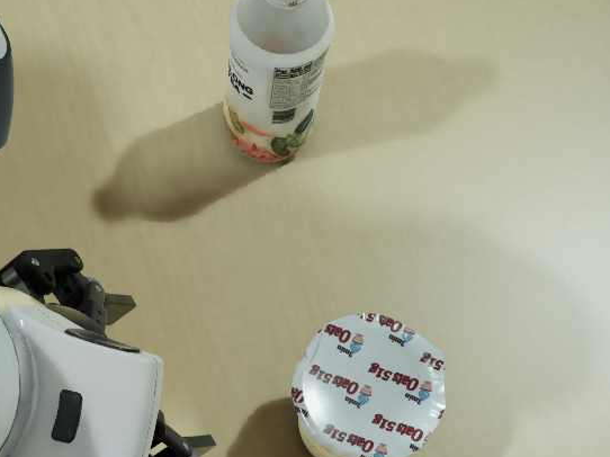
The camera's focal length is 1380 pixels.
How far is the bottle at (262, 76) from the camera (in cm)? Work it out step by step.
Physical size ~ 6.4 cm
Edges: (227, 74), (321, 80)
Apparent size = sqrt((321 - 227)**2 + (80 - 74)**2) = 94 px
Distance from the camera = focal length * physical size / apparent size = 1380 * 6.4 / 94 = 94.0 cm
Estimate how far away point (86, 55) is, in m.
1.035
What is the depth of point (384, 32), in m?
1.055
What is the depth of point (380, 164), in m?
1.018
